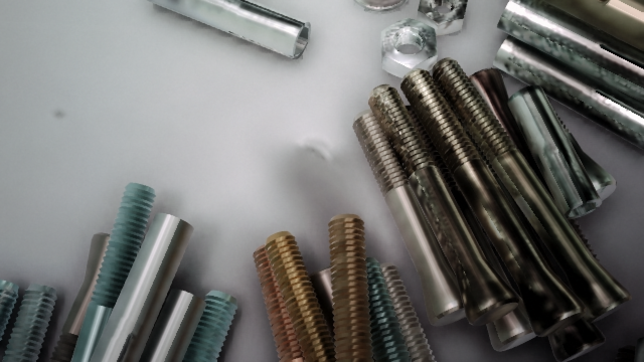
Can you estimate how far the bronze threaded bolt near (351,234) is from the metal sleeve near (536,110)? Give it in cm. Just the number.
5.4

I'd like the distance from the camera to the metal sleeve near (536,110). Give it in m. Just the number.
0.163

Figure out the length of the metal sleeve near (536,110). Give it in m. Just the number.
0.032

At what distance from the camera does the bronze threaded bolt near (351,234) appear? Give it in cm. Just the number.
14.6

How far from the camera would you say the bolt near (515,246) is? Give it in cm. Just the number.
14.9

